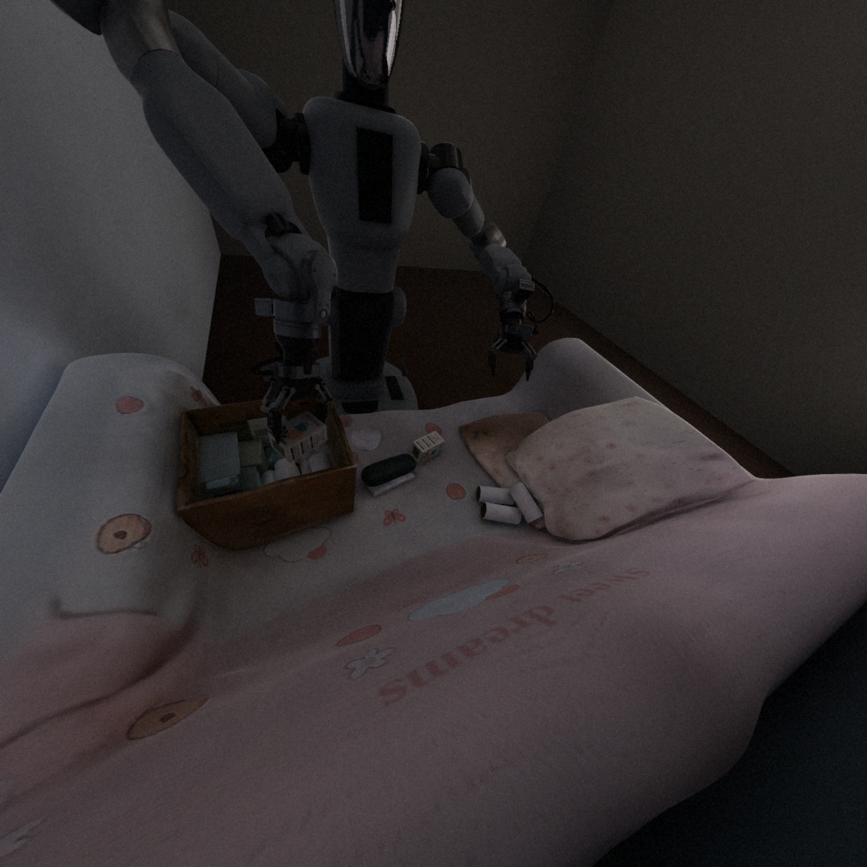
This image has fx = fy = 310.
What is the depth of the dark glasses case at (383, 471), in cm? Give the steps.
True size ≈ 15.8 cm
Endpoints: (362, 480), (414, 459)
Apparent size = √((414 - 362)² + (480 - 459)²) = 56 px
Depth = focal length × true size / apparent size = 310 × 15.8 / 56 = 87.5 cm
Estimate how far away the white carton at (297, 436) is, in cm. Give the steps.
True size ≈ 10.1 cm
Endpoints: (275, 449), (323, 423)
Apparent size = √((323 - 275)² + (449 - 423)²) = 55 px
Depth = focal length × true size / apparent size = 310 × 10.1 / 55 = 56.9 cm
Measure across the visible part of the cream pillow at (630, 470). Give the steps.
True size ≈ 32.8 cm
Endpoints: (606, 403), (649, 522)
Apparent size = √((649 - 606)² + (522 - 403)²) = 127 px
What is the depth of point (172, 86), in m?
0.363
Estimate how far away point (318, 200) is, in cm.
72.1
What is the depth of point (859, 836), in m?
0.184
